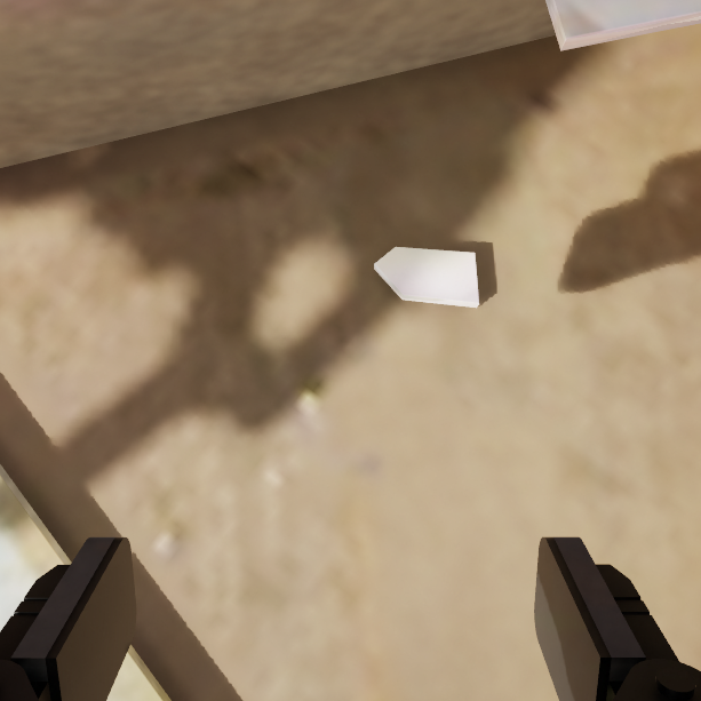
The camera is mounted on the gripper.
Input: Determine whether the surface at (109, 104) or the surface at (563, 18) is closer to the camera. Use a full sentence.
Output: The surface at (109, 104) and the surface at (563, 18) differ in depth, and the closer of them is the surface at (563, 18).
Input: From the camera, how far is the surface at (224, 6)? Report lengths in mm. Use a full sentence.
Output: From where the picture was taken, the surface at (224, 6) is about 223mm away.
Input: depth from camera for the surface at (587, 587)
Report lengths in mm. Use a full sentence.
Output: Along the camera's viewing axis, the surface at (587, 587) is 129mm out.
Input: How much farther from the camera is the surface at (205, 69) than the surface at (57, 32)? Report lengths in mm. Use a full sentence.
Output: Compared with the surface at (57, 32), the surface at (205, 69) is farther from the lens by 35mm.
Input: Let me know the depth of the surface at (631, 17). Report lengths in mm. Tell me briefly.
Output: The camera is separated from the surface at (631, 17) by 176mm.
